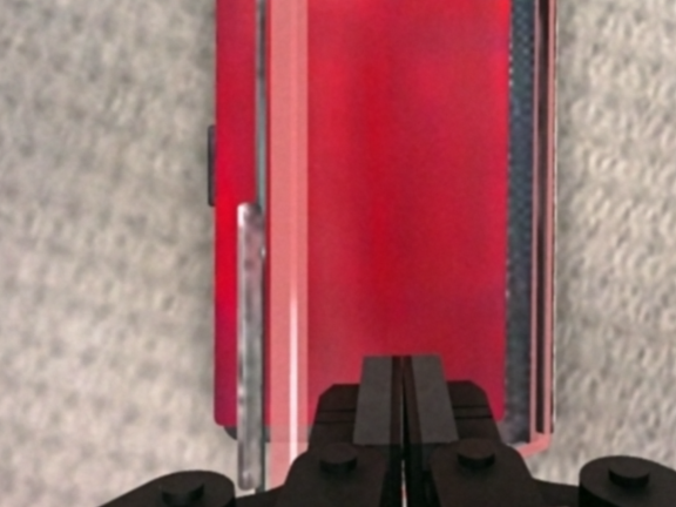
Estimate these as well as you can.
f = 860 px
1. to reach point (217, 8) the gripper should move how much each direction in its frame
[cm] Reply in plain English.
4.3 cm to the left, 7.2 cm up and 7.5 cm forward to get there.
